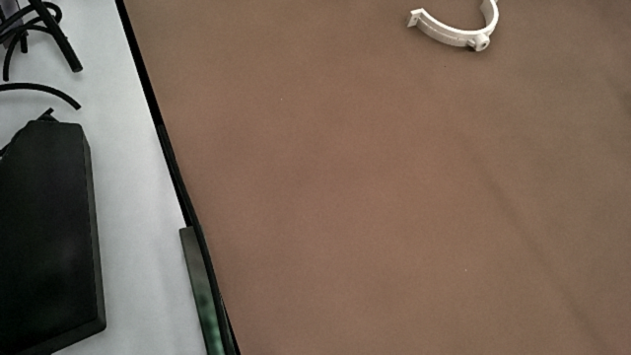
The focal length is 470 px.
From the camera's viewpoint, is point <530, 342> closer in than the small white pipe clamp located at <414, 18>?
Yes.
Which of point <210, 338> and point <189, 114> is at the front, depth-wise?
Point <210, 338> is closer.
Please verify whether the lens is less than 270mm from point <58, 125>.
No.
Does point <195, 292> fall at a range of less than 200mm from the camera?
No.
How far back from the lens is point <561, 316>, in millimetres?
Roughly 429mm from the viewpoint.
